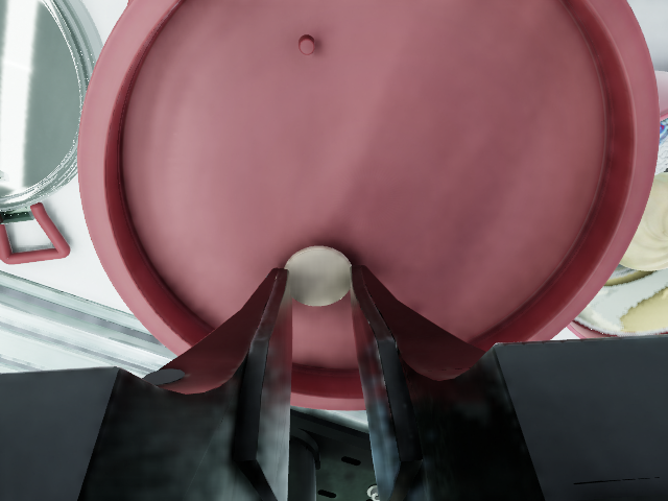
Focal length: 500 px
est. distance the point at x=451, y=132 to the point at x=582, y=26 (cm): 3.8
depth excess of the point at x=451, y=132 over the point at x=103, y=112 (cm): 2.1
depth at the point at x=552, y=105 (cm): 13.1
